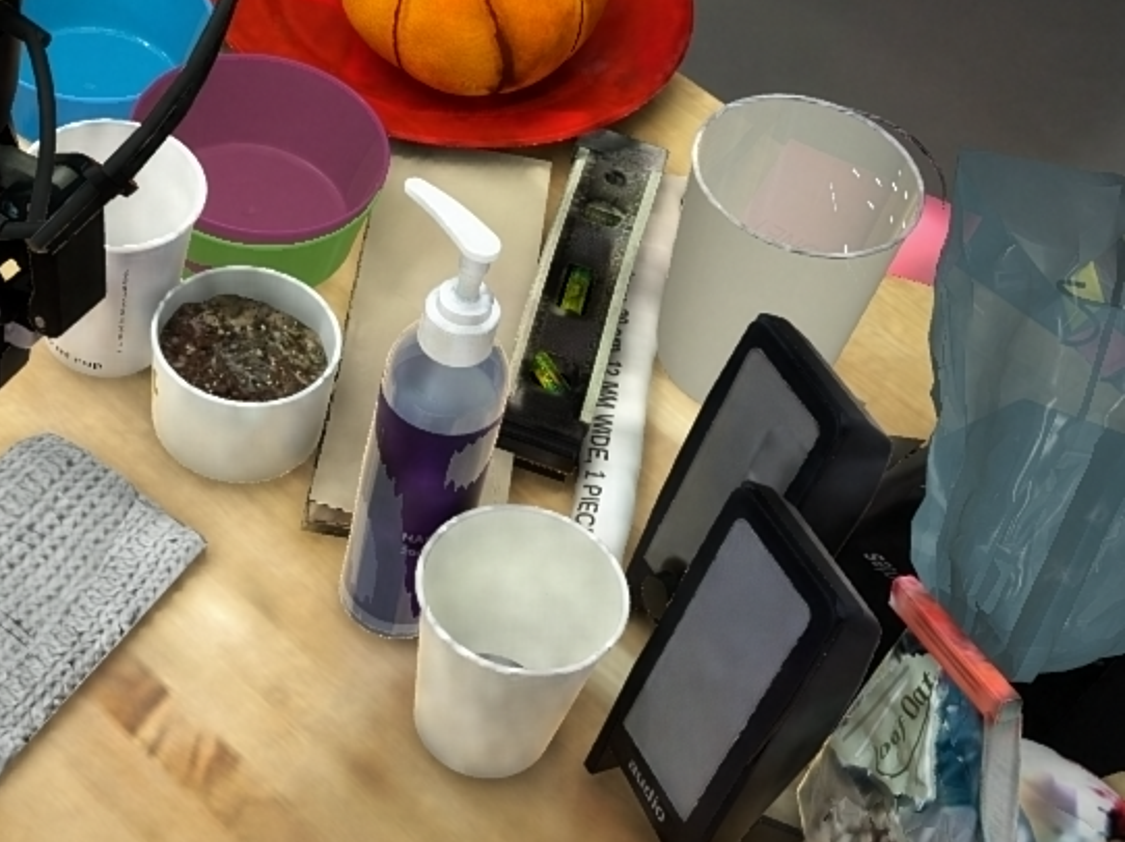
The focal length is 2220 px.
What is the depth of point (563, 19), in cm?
106.3
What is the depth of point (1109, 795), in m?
0.834
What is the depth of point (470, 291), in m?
0.775
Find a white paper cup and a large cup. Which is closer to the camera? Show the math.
White paper cup: pixel (536, 606), depth ≈ 87.4 cm
Large cup: pixel (812, 239), depth ≈ 101.5 cm
Compare the depths: 87.4 < 101.5
Closer: white paper cup
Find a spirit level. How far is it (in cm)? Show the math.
Location: (546, 349)
Edge pixels: (530, 290), (618, 315)
Span in the image = √((618 − 530)² + (315 − 290)²) = 91 px
Physical span ≈ 4.2 cm
Distance = focal length × physical span / span in the image = 2220 × 4.2 / 91 = 102.5 cm
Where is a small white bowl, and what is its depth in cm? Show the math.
Location: (235, 446)
Edge pixels: (247, 265), (247, 482)
Span in the image = 482 − 265 = 217 px
Physical span ≈ 9.4 cm
Distance = focal length × physical span / span in the image = 2220 × 9.4 / 217 = 96.2 cm
